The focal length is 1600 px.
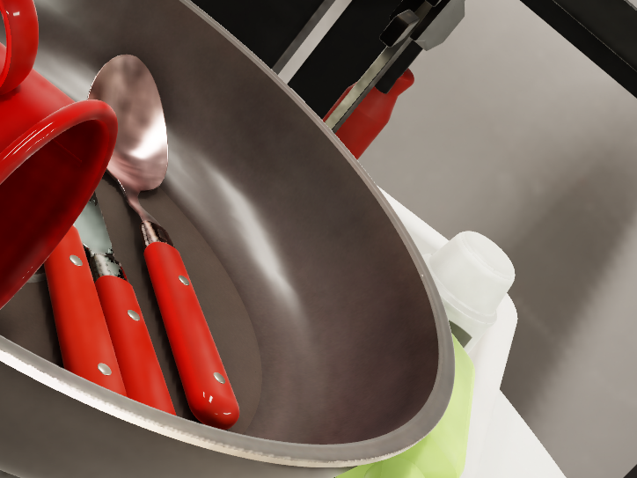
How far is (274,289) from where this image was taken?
61.9cm

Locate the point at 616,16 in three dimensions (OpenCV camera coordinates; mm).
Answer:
(146, -109, 786)

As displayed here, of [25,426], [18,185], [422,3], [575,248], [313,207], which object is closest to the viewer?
[25,426]

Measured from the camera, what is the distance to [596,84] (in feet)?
6.559

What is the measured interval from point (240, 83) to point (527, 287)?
147.7 cm

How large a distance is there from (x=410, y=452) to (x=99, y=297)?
0.376ft

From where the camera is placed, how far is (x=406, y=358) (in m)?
0.561

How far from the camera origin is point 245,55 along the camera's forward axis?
2.157 feet

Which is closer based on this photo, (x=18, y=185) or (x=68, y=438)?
(x=68, y=438)

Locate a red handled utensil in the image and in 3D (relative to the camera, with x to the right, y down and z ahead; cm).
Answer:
[136, 153], at (-7.2, -3.4, 63.7)

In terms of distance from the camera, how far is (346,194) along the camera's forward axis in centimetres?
63.3

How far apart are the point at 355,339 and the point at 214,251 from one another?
2.84 inches

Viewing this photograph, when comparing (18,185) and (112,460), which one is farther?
(18,185)

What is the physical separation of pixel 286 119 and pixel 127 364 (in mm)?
180

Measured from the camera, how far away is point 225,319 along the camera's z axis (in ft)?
1.929

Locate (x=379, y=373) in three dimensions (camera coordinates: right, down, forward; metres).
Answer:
(0.022, 0.047, 0.565)

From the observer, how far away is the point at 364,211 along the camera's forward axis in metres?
0.625

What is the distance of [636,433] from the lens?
6.957ft
